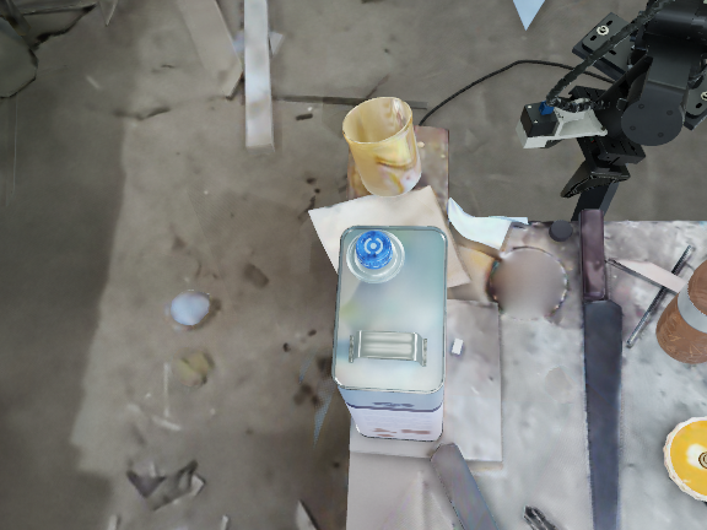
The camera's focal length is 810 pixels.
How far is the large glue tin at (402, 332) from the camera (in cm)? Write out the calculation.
Real size ≈ 11.4 cm
Edge pixels: (334, 330), (446, 334)
Size in pixels = √((446 - 334)² + (334 - 330)²) = 112 px
Distance = focal length × real size / size in pixels = 810 × 11.4 / 112 = 82.4 cm
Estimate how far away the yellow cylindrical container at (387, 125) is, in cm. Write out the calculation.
Real size ≈ 14.2 cm
Edge pixels: (373, 98), (390, 197)
Size in pixels = √((390 - 373)² + (197 - 98)²) = 100 px
Distance = focal length × real size / size in pixels = 810 × 14.2 / 100 = 115.0 cm
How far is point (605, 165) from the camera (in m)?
0.92
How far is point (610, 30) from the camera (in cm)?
120.8
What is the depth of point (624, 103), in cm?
82.3
